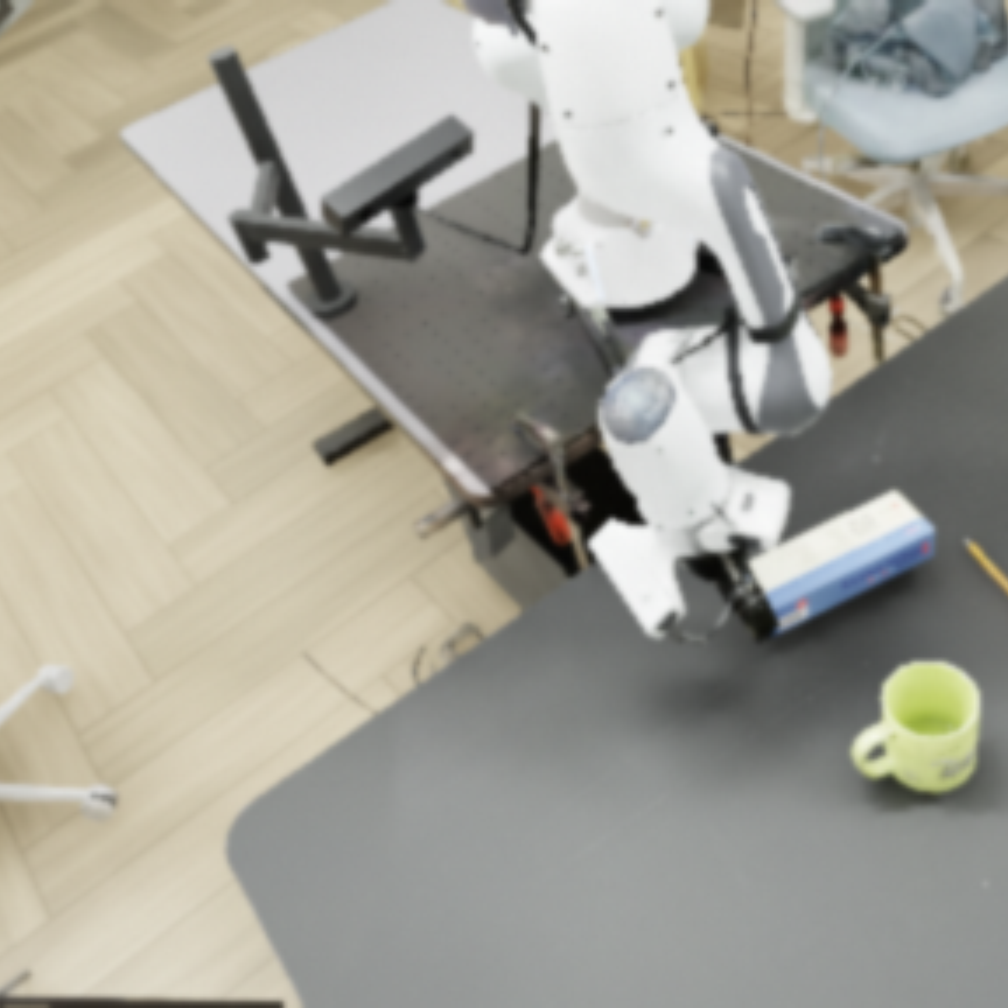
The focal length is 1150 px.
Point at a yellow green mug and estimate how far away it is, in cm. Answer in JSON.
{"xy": [936, 729], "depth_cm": 112.7}
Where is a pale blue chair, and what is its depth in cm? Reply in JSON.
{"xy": [880, 124], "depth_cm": 240.3}
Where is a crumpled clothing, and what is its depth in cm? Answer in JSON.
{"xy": [939, 26], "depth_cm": 240.6}
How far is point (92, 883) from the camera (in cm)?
213.4
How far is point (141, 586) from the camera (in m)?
2.67
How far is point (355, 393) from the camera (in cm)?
300.1
